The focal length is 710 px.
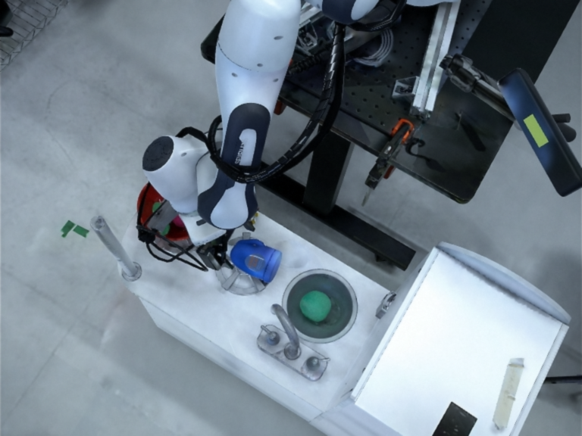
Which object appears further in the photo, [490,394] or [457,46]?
[457,46]

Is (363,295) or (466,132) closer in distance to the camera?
(466,132)

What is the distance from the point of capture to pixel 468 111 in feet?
4.505

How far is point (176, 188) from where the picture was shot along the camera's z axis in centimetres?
121.3

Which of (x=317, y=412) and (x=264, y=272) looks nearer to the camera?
(x=264, y=272)

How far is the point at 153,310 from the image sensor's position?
1670 millimetres

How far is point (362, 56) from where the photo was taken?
1390 millimetres

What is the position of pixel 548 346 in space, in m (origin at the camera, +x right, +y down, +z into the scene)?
(0.420, 0.209, 1.157)

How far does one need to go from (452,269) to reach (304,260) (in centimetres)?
45.6

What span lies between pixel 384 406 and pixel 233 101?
1.719 ft

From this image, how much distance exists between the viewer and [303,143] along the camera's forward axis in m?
0.998

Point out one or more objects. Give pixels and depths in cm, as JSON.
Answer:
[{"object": "toy tap spout", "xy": [276, 310], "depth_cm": 138.2}, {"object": "blue bottle", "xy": [264, 266], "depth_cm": 149.0}]

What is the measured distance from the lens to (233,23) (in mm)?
968

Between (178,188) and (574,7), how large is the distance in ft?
2.971

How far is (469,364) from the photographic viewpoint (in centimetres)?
114.1

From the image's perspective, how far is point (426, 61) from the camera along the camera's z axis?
4.418 ft

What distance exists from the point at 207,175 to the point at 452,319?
467mm

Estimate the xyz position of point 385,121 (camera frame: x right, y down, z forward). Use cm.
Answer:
(17.9, -18.3, 134.6)
